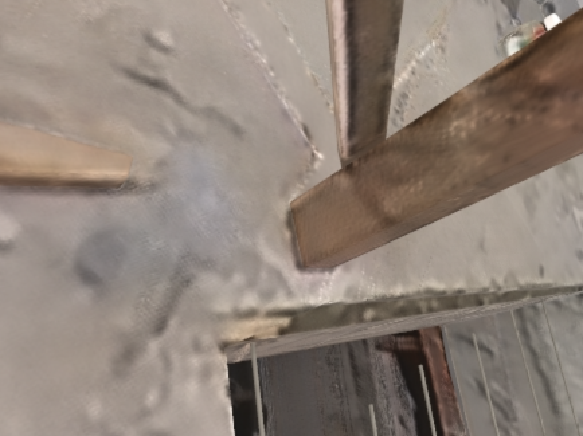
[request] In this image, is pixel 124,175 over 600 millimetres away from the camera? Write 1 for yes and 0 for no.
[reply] 0
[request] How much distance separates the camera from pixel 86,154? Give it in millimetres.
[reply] 380
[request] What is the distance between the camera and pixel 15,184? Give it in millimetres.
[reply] 365
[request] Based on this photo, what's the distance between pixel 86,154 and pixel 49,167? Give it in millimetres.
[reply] 29
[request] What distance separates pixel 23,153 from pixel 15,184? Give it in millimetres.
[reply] 27
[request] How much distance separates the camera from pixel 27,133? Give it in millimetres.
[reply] 359
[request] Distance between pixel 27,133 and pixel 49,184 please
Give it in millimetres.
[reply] 40
